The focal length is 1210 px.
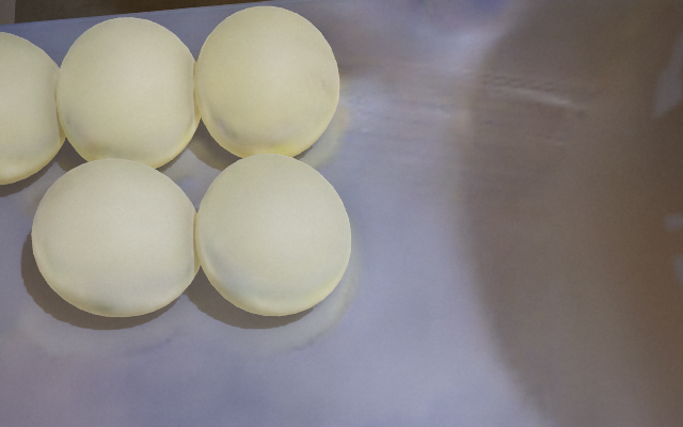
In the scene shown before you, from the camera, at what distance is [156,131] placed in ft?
1.110

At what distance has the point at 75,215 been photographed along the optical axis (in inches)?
12.38

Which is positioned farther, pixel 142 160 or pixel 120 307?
pixel 142 160

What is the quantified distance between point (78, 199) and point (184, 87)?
0.157 ft

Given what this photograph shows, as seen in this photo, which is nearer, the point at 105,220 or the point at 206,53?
the point at 105,220

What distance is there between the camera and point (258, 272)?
1.023 ft

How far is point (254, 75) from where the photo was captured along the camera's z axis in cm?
33.1

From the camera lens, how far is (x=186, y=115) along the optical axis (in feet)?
1.130

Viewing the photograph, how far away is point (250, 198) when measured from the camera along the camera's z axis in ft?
1.029

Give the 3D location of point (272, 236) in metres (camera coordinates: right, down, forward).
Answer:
(-0.018, 0.006, 0.310)

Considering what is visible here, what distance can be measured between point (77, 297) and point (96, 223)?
2.2 cm

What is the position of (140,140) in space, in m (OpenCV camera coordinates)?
(-0.056, -0.020, 0.338)

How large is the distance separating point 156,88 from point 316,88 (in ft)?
0.146

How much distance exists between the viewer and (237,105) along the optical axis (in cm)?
33.3

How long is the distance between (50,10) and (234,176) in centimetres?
70.1

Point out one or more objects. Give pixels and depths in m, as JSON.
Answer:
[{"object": "dough ball", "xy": [121, 206], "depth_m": 0.315}]

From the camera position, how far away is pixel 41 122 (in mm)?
341
